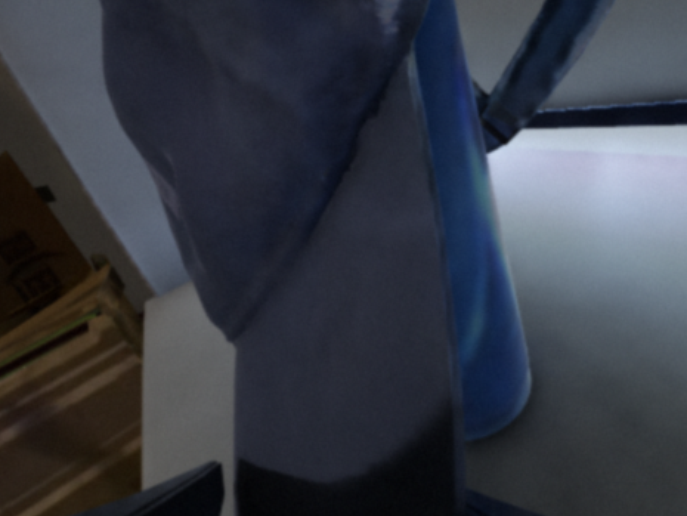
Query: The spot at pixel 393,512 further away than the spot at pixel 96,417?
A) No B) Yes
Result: A
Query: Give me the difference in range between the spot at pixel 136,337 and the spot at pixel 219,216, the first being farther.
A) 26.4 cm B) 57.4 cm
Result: B
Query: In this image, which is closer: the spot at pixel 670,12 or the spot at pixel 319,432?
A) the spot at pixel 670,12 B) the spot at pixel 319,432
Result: B
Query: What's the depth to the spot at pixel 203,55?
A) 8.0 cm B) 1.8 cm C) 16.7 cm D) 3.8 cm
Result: A
